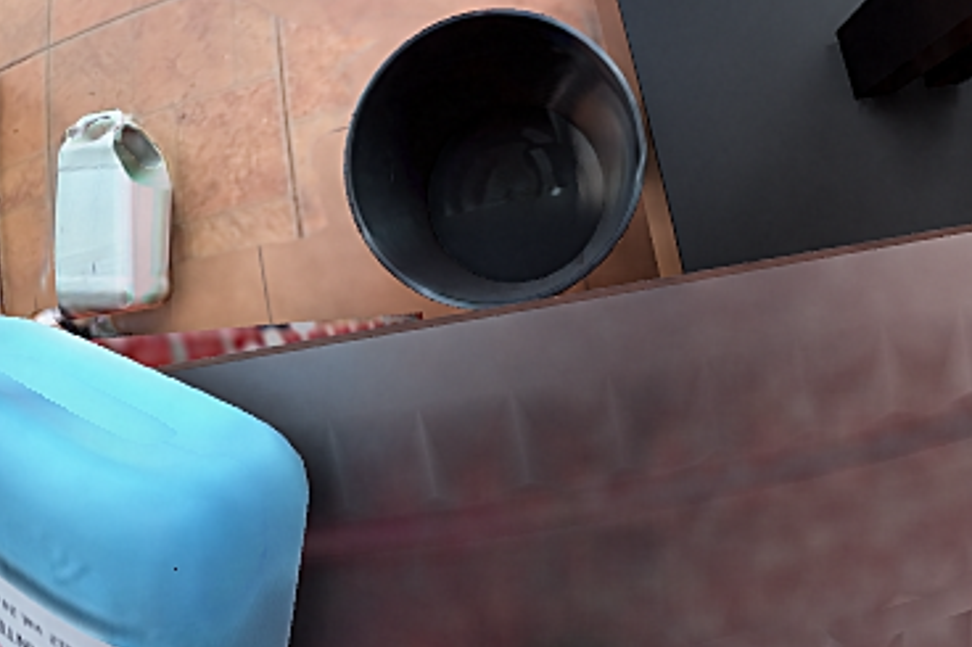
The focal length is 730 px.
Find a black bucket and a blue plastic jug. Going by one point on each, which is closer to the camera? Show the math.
Black bucket: at (460, 138), depth ≈ 97.0 cm
Blue plastic jug: at (11, 455), depth ≈ 8.7 cm
Depths: 8.7 < 97.0
Closer: blue plastic jug
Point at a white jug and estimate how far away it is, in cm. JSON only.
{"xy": [125, 175], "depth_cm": 85.2}
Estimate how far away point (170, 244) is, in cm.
95.4
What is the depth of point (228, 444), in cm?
12.3
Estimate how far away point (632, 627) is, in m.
0.156
